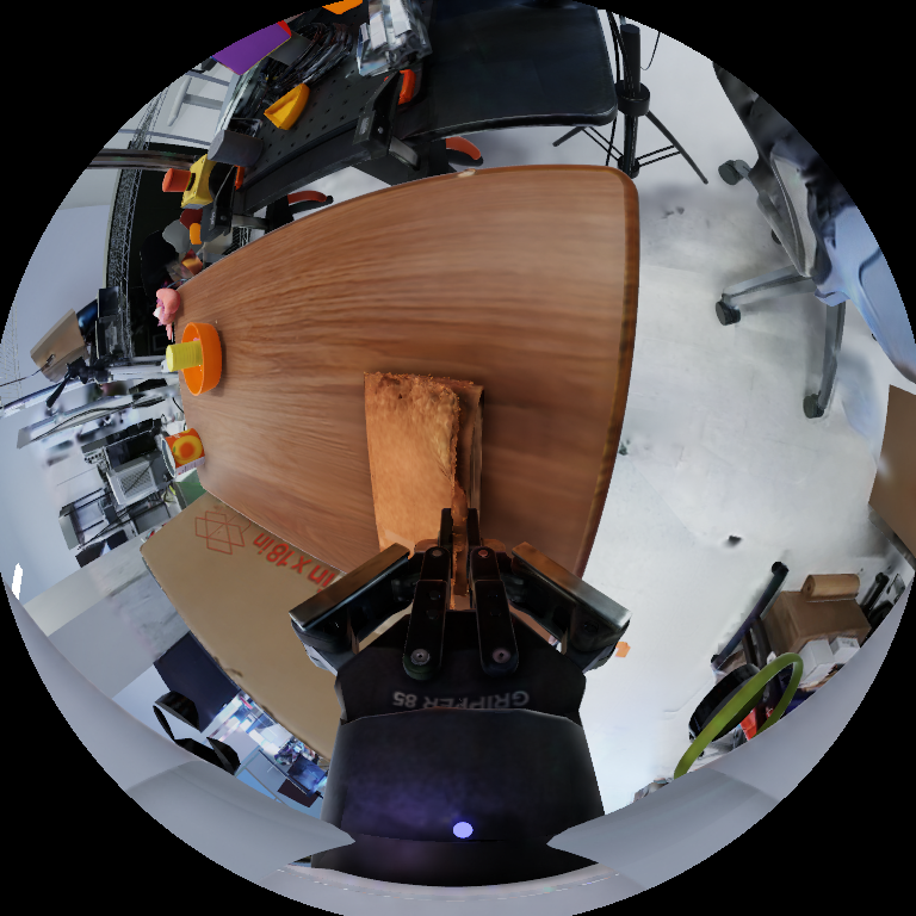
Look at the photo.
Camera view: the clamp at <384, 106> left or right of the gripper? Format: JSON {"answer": "left"}
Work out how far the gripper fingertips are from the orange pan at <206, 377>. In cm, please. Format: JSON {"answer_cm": 32.2}
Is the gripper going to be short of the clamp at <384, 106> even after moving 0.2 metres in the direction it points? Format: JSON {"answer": false}
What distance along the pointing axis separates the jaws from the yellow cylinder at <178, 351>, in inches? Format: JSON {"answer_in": 4.2}
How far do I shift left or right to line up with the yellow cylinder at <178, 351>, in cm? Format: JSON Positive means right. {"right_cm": -29.6}
